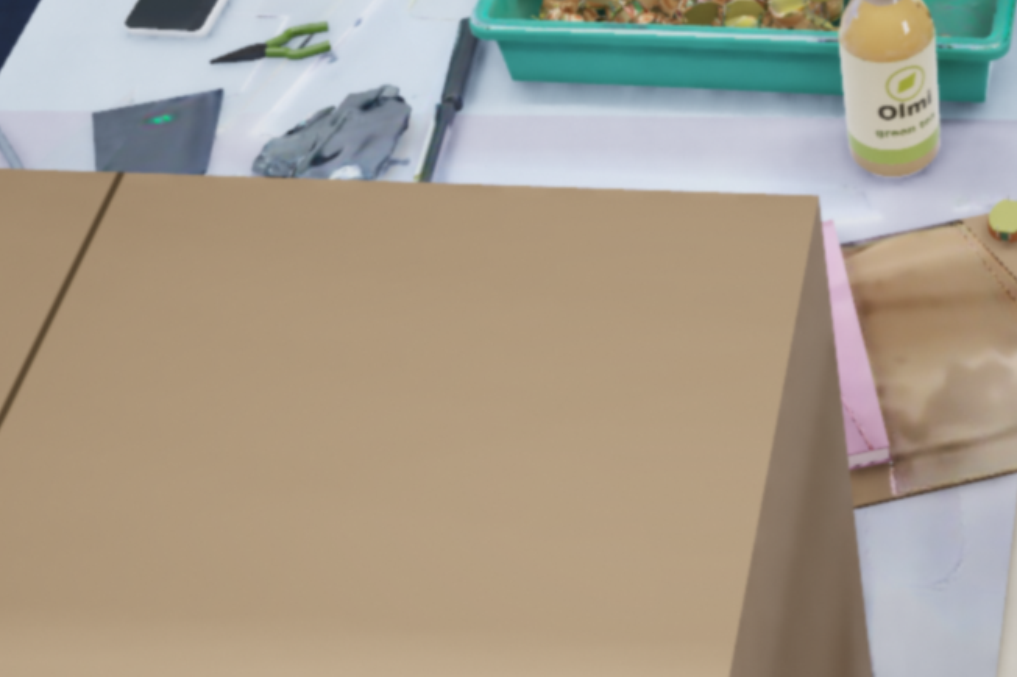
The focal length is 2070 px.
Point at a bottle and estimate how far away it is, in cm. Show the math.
Position in the image: (903, 131)
Endpoints: (842, 85), (937, 78)
Span in pixels = √((937 − 842)² + (85 − 78)²) = 95 px
Physical span ≈ 7.0 cm
Distance from the camera = focal length × physical span / span in pixels = 2070 × 7.0 / 95 = 152.5 cm
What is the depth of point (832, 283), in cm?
148.4
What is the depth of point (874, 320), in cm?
148.1
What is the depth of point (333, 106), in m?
1.701
